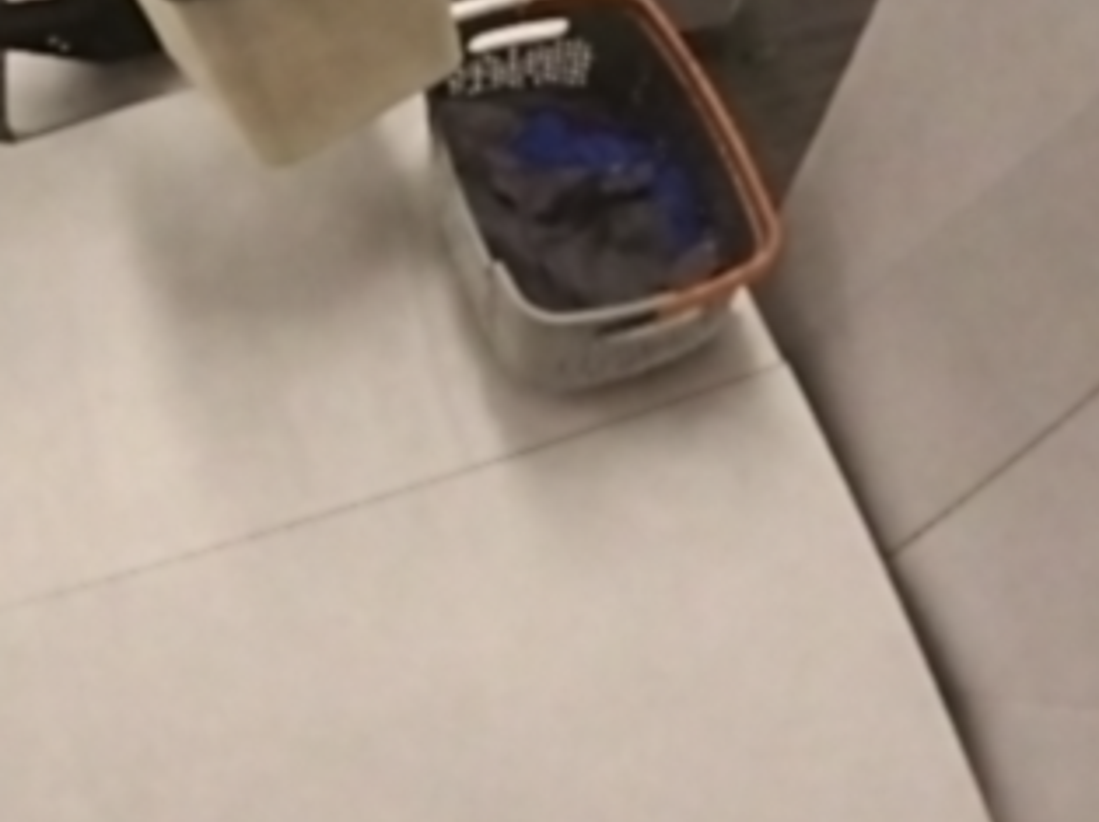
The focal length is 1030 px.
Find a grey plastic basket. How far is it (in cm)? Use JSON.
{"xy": [628, 40], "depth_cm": 107.4}
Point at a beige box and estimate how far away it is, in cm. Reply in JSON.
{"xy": [365, 5], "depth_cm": 81.2}
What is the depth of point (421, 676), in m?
0.90
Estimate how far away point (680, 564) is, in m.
0.95
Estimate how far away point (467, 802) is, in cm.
85.1
